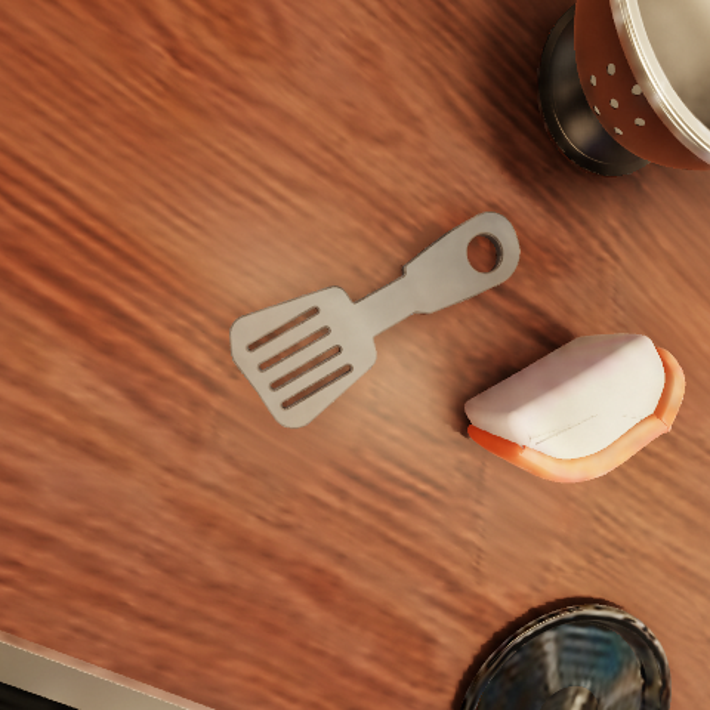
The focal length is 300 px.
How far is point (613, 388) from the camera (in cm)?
8.3
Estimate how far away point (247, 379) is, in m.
0.09
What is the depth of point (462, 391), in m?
0.11
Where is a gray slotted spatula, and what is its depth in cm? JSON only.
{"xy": [395, 302], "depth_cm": 9.6}
